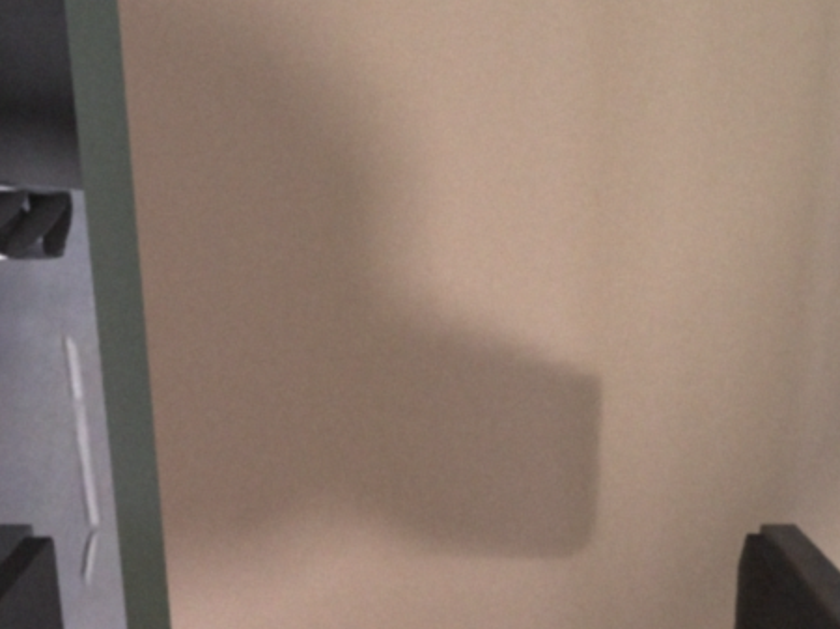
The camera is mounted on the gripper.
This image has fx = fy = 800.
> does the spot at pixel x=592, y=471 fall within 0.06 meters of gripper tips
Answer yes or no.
Yes
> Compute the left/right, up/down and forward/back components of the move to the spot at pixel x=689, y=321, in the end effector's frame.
0.044 meters right; 0.027 meters up; 0.033 meters forward
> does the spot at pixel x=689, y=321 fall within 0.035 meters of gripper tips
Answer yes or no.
No
